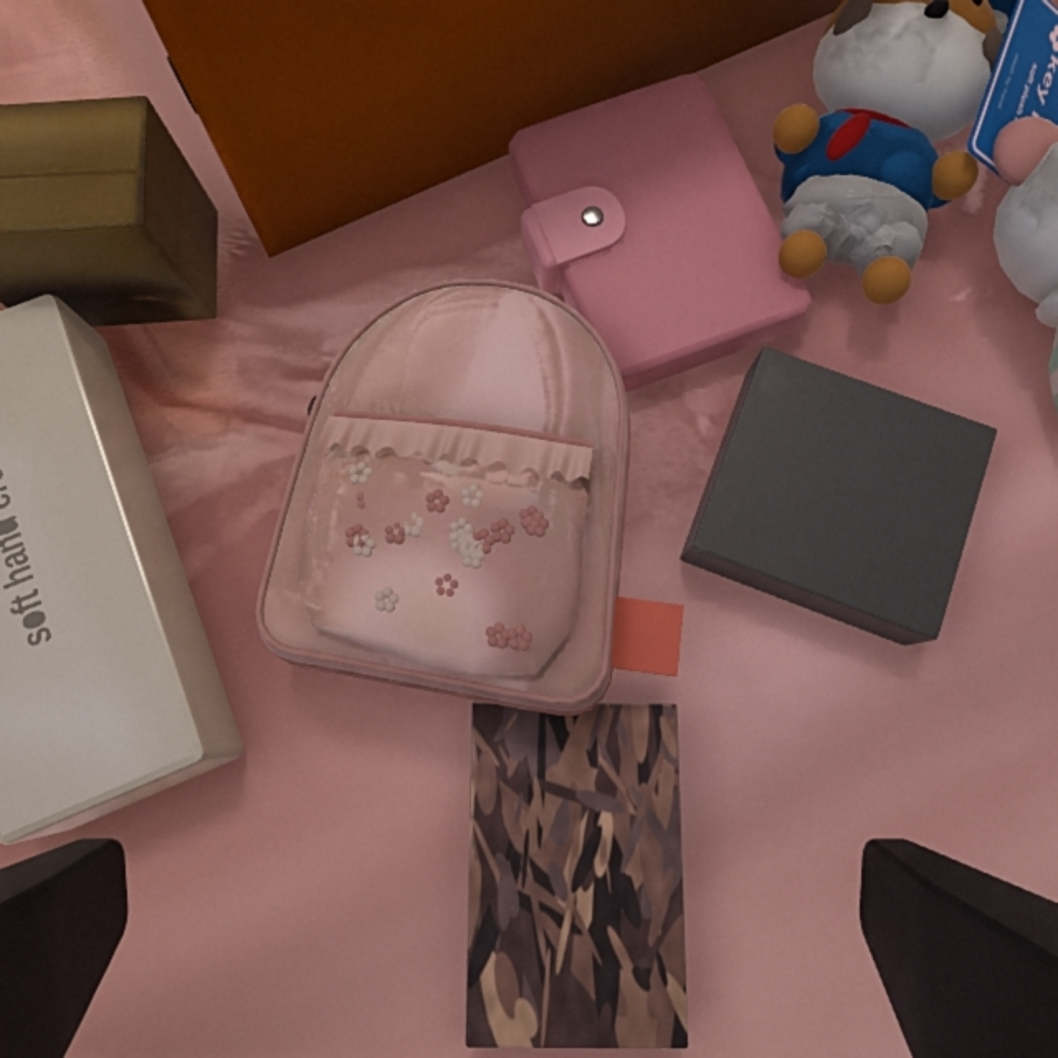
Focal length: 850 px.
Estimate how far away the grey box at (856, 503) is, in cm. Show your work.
Real span ~ 7.2 cm
Opposite edges: (717, 454), (965, 542)
Apparent span = sqrt((965 - 717)**2 + (542 - 454)**2) = 263 px
Distance = focal length * real span / apparent span = 850 * 7.2 / 263 = 23.3 cm
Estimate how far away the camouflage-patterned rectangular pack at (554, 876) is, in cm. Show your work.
Real span ~ 5.5 cm
Opposite edges: (468, 876), (682, 876)
Apparent span = 682 - 468 = 214 px
Distance = focal length * real span / apparent span = 850 * 5.5 / 214 = 21.8 cm
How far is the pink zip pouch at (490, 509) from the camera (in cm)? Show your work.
Real span ~ 10.8 cm
Opposite edges: (456, 695), (532, 287)
Apparent span = sqrt((532 - 456)**2 + (695 - 287)**2) = 415 px
Distance = focal length * real span / apparent span = 850 * 10.8 / 415 = 22.1 cm
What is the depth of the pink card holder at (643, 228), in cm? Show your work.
Real span ~ 9.2 cm
Opposite edges: (604, 101), (700, 365)
Apparent span = sqrt((700 - 604)**2 + (365 - 101)**2) = 281 px
Distance = focal length * real span / apparent span = 850 * 9.2 / 281 = 27.8 cm
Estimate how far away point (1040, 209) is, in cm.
23.8
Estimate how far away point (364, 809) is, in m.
0.24
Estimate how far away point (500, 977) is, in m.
0.21
